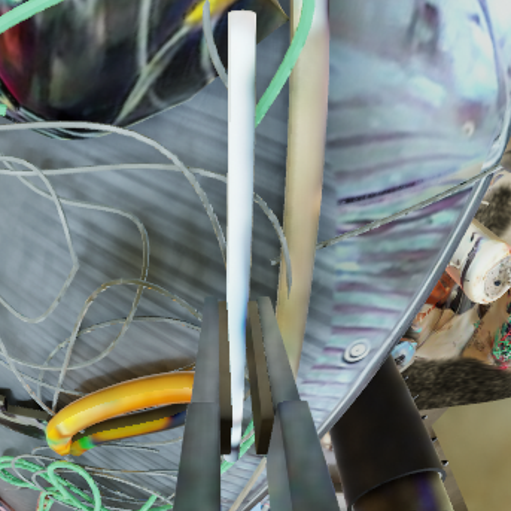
* **the orange handled pliers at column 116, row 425 distance from fingertips (m):** 0.14
